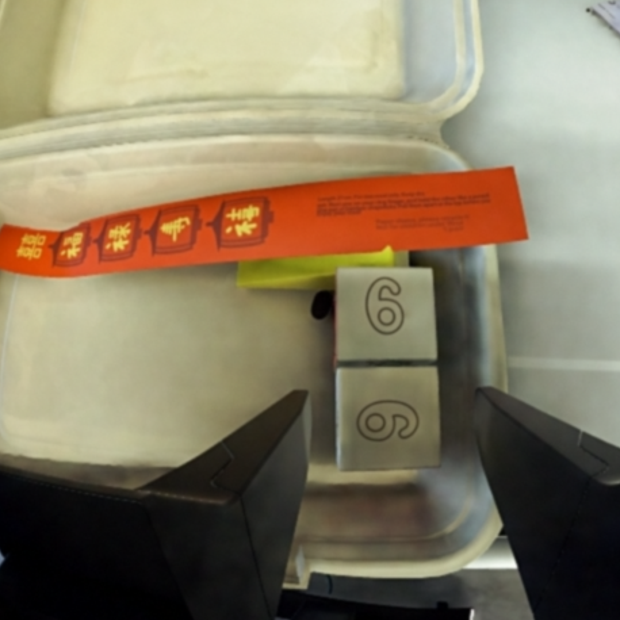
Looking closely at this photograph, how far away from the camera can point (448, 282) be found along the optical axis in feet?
0.47

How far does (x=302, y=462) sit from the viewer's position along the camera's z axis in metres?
0.09

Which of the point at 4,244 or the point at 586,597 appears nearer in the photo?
the point at 586,597

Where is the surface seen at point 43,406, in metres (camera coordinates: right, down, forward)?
(-0.109, 0.039, 0.151)

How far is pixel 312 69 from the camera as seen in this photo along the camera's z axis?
18.3cm

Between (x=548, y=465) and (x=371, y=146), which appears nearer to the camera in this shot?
(x=548, y=465)

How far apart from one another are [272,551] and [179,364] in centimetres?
9.6

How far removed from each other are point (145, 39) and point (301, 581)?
0.24m

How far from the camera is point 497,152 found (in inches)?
6.66

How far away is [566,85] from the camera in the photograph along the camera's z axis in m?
0.17

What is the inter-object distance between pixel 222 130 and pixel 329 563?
14.7cm

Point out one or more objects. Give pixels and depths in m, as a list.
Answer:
- cube (367, 424): 0.119 m
- orange strip (456, 219): 0.134 m

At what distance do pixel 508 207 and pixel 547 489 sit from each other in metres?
0.10

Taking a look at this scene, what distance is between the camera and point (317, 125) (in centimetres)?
14.6

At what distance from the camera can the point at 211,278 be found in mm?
163

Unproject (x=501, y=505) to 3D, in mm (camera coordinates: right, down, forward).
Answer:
(41, 43, 81)

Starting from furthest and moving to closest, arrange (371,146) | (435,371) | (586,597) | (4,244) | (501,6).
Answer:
1. (501,6)
2. (4,244)
3. (371,146)
4. (435,371)
5. (586,597)

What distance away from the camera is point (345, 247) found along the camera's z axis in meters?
0.14
